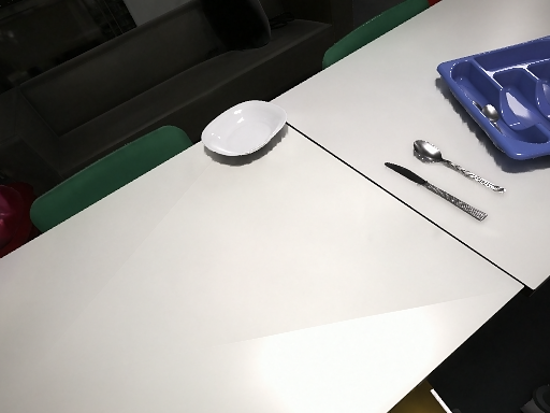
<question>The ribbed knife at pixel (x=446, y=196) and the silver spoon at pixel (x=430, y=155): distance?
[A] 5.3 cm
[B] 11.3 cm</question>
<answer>B</answer>
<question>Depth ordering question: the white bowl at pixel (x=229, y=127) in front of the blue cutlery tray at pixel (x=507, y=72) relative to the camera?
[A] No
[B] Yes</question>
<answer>A</answer>
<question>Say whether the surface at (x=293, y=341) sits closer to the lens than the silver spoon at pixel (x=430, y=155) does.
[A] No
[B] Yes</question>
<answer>B</answer>
